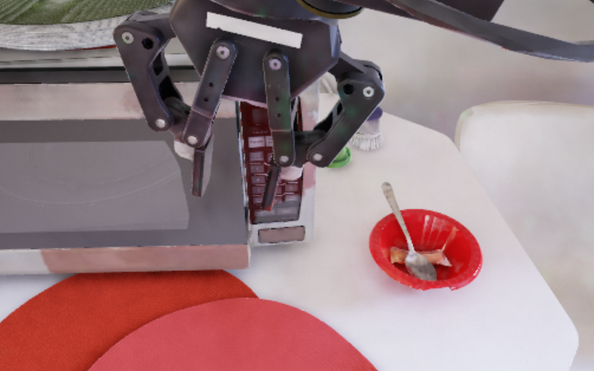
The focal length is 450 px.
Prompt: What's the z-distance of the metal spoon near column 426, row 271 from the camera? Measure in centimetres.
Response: That's 61.8 cm.

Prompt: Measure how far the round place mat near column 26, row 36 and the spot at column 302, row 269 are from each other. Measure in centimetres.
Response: Straight line: 44.0 cm.

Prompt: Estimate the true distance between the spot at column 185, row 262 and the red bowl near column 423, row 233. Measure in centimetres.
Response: roughly 34.3 cm

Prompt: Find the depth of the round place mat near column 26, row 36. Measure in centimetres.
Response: 49.3 cm from the camera.

